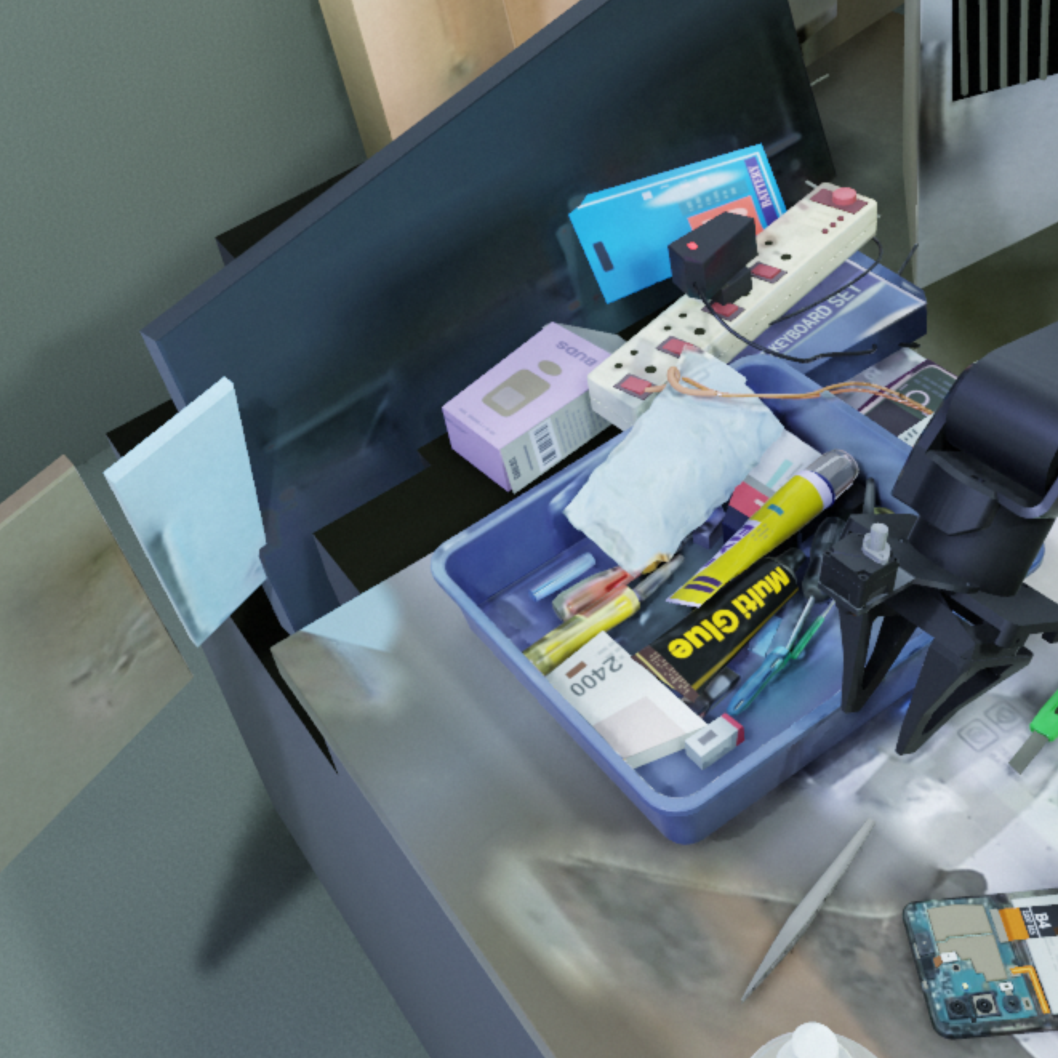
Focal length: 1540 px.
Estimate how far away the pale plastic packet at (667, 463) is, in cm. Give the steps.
Real size ≈ 7.7 cm
Endpoints: (630, 431), (718, 507)
Size in pixels = √((718 - 630)² + (507 - 431)²) = 116 px
Distance = focal length · real size / size in pixels = 1540 · 7.7 / 116 = 102.2 cm
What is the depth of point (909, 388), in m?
1.089
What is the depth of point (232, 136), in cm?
238.7
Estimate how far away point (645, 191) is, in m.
1.196
